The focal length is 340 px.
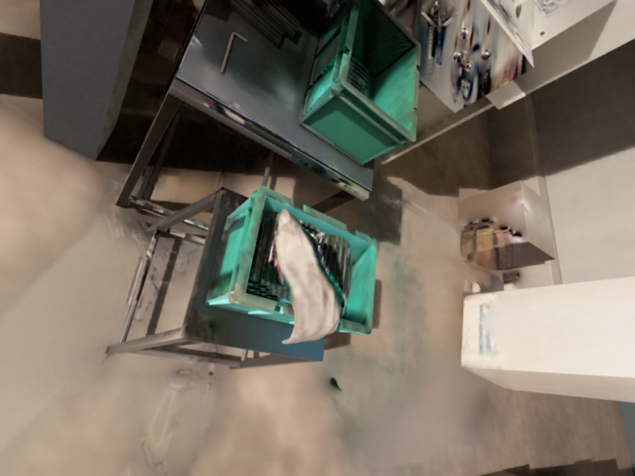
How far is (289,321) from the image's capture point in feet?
2.345

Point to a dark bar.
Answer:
(259, 26)

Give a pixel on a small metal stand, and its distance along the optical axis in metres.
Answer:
(209,328), 0.624 metres

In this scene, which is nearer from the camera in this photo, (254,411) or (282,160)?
(254,411)

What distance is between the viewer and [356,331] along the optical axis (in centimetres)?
63.3

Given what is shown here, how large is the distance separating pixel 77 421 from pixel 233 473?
505mm

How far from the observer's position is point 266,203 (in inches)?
23.99

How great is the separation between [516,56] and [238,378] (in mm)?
1317

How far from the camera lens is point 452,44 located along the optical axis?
2.998ft

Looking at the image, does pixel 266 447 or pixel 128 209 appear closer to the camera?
pixel 128 209

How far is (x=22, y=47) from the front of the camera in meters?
1.029

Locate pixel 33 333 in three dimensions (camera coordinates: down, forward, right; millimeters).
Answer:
(251, 892, -750)

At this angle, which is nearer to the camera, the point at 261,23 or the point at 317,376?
the point at 261,23

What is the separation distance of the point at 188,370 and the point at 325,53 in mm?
1007

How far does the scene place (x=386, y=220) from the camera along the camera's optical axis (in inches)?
74.75

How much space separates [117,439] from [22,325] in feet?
1.319

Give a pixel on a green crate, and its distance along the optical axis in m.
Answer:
(386,62), 0.833 m

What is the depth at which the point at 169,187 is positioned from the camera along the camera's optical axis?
1.202 meters

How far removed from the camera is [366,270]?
0.700 meters

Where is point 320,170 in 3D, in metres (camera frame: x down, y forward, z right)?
(-0.142, 0.716, 0.007)

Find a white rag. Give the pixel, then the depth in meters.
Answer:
[312, 300], 0.569 meters
